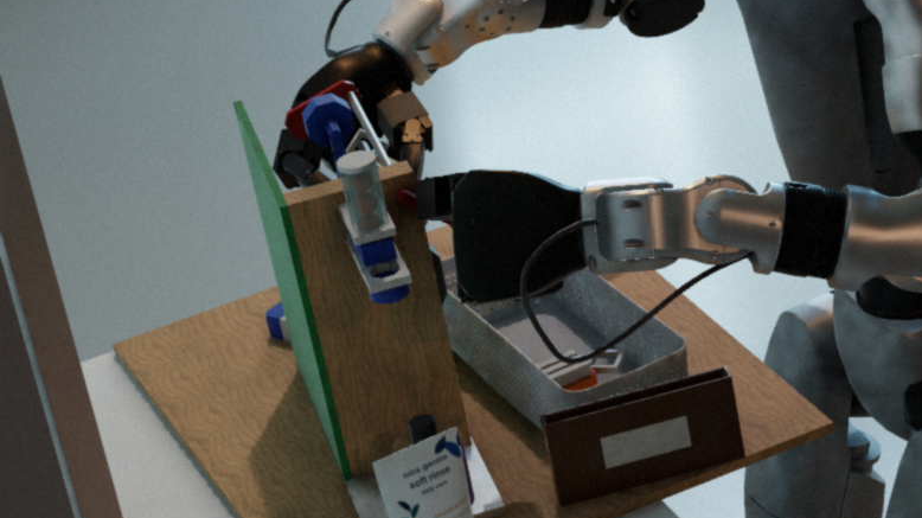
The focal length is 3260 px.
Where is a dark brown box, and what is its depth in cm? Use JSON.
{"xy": [668, 441], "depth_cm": 218.6}
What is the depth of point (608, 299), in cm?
233.9
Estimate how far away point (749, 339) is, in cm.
391.8
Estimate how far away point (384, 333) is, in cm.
221.3
